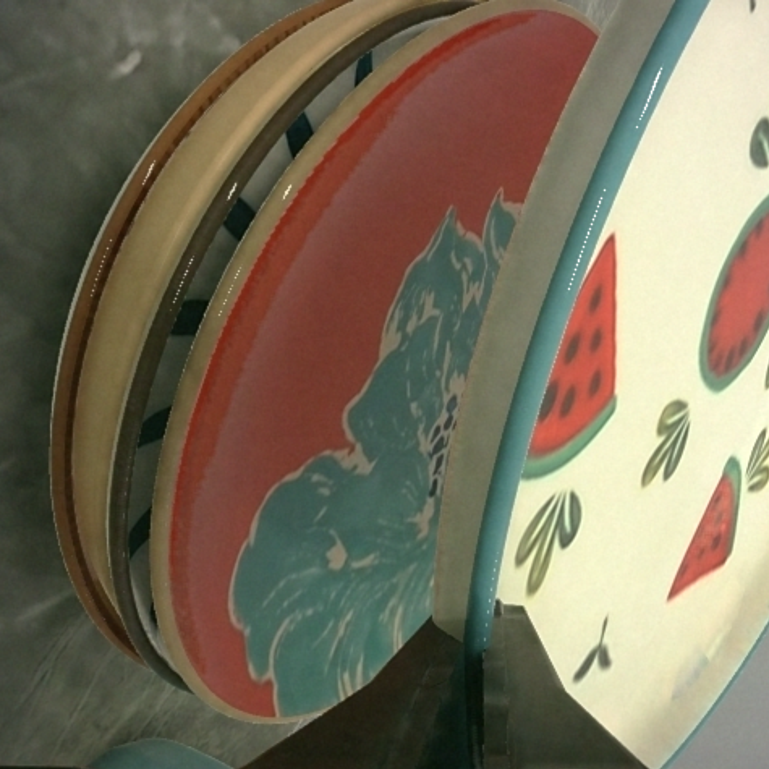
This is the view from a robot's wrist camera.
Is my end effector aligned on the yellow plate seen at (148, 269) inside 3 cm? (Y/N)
N
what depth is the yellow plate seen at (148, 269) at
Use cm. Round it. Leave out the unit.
19
